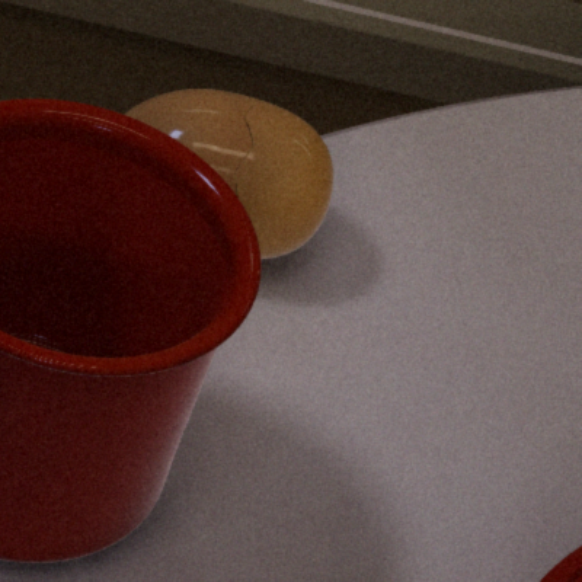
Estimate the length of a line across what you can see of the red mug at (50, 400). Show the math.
True size: about 11.4 cm
Edge pixels: (28, 562), (92, 104)
Size in pixels = sqrt((92 - 28)^2 + (562 - 104)^2) = 462 px
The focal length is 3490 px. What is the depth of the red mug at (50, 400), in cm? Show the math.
Depth = focal length * true size / size in pixels = 3490 * 11.4 / 462 = 86.1 cm
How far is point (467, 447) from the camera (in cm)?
92.7
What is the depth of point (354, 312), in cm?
95.4
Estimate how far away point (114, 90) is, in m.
2.13
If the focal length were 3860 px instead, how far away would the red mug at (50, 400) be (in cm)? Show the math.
Depth = focal length * true size / size in pixels = 3860 * 11.4 / 462 = 95.2 cm
